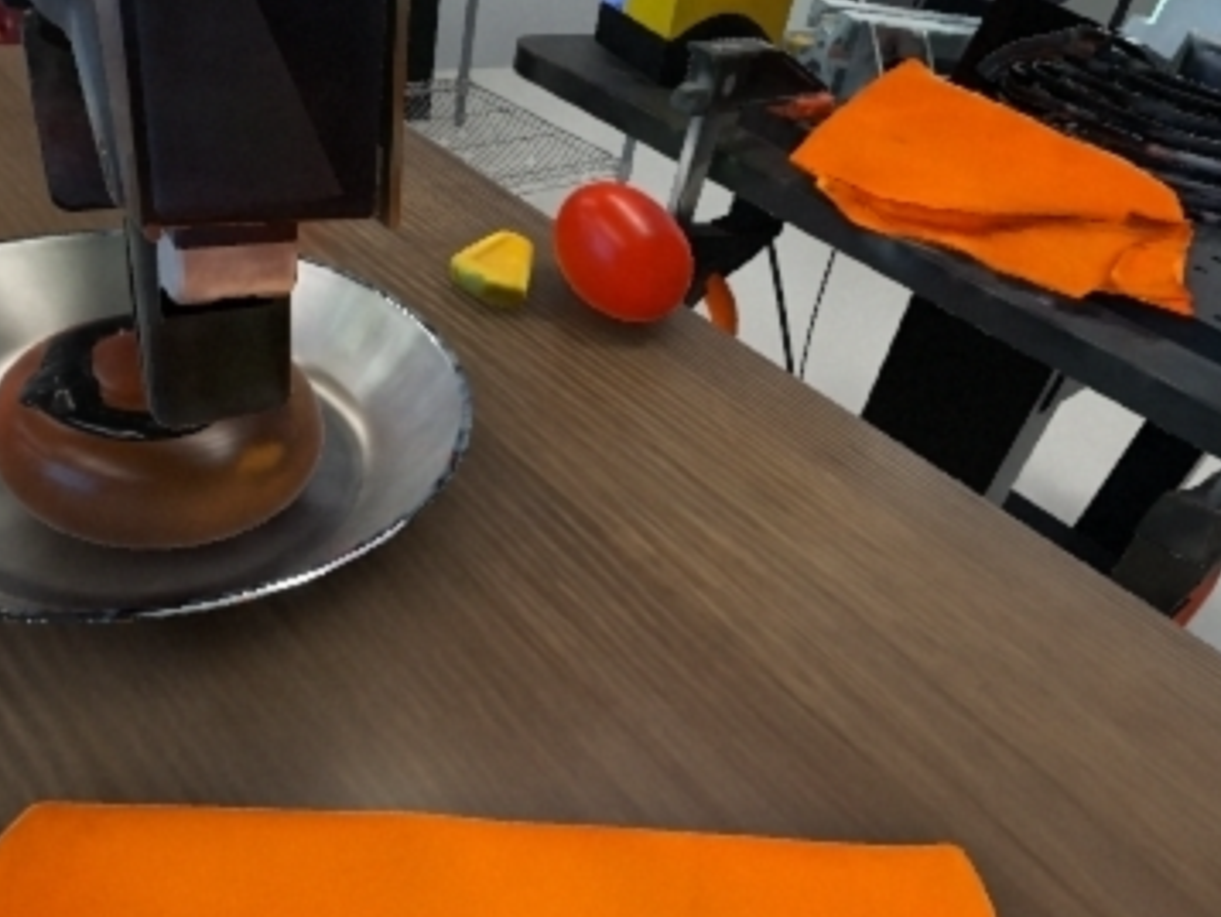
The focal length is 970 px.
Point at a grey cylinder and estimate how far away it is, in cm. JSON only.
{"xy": [1195, 59], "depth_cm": 47.3}
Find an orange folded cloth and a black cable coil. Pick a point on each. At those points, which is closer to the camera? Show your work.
Orange folded cloth: at (1116, 217), depth ≈ 40.5 cm
Black cable coil: at (1147, 87), depth ≈ 46.7 cm
Comparison: 40.5 < 46.7
Answer: orange folded cloth
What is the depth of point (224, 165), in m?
0.110
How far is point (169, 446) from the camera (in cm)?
18.3
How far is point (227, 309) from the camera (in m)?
0.155
